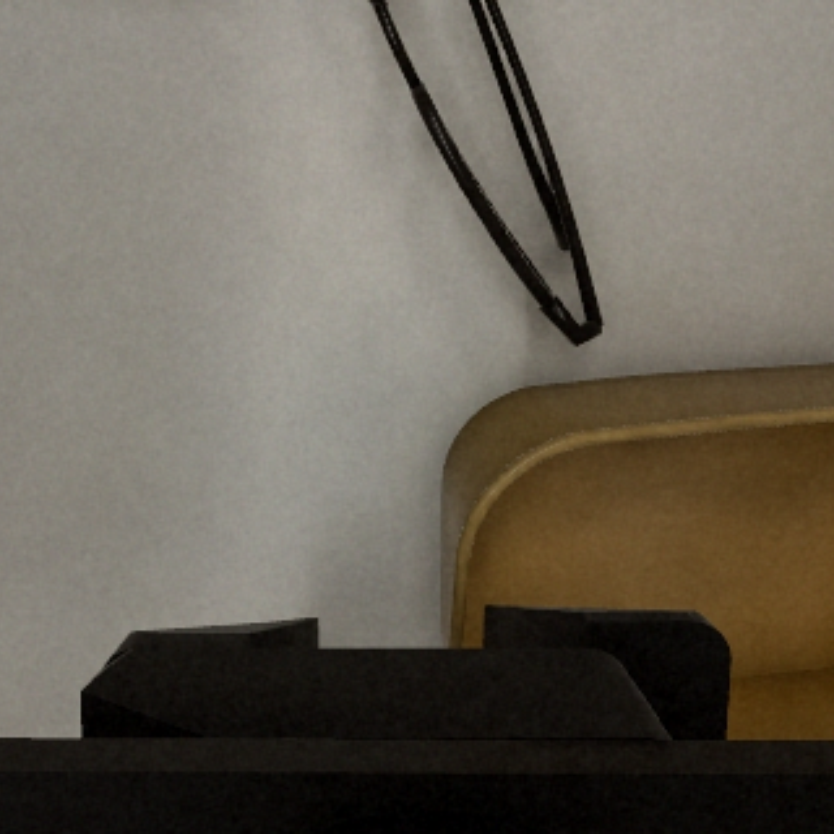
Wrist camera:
(1) tcp to point (191, 559) along the approach axis, how far
Report lengths in m. A rough figure will do.
Solution: About 0.03 m along the axis.
(2) What is the two-direction offset between the gripper axis and point (191, 559), in m? A rough figure will do.
Solution: 0.06 m left and 0.01 m up should do it.
